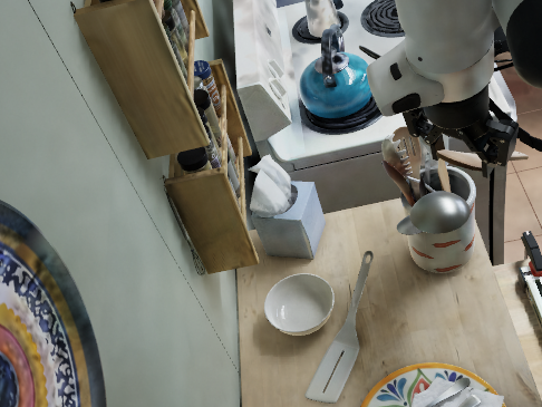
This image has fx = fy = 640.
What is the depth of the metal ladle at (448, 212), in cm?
102.4
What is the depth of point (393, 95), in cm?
66.1
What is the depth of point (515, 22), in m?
0.536
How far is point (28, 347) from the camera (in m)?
0.514
